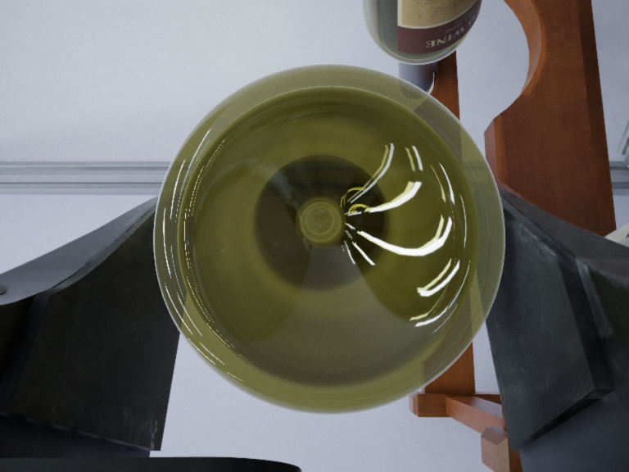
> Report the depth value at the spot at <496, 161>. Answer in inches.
8.5 inches.
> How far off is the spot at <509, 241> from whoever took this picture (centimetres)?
11.8 centimetres.
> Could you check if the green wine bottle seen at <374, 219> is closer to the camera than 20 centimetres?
Yes.
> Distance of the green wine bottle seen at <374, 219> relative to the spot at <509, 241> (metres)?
0.029 metres.
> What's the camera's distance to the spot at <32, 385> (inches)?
2.9 inches.
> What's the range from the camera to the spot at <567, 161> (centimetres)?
21.6 centimetres.
